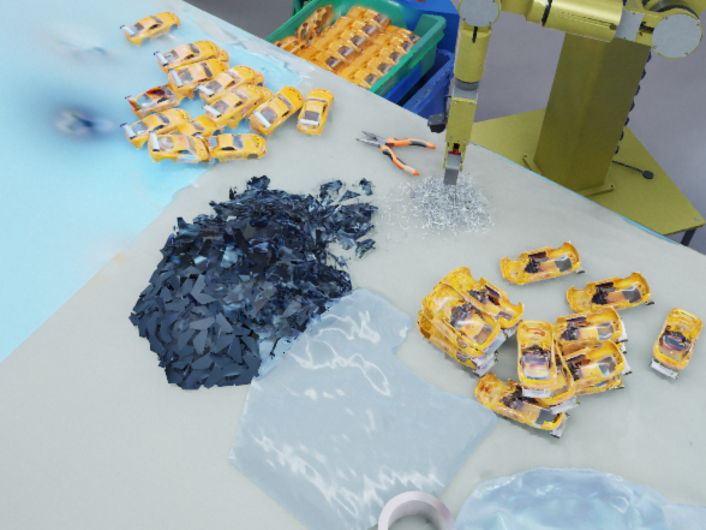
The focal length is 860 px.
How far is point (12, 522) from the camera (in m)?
1.138
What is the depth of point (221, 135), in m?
1.637
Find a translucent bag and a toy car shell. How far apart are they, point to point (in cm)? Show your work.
Translucent bag: at (319, 421), depth ~ 122.8 cm
Toy car shell: at (165, 18), depth ~ 192.0 cm
Gap in the image plane ~ 77.6 cm
Depth gap = 192.0 - 122.8 = 69.2 cm
Straight-line distance = sqrt(gap in the image plane**2 + depth gap**2) = sqrt(77.6**2 + 69.2**2) = 104.0 cm
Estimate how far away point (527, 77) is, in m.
2.947
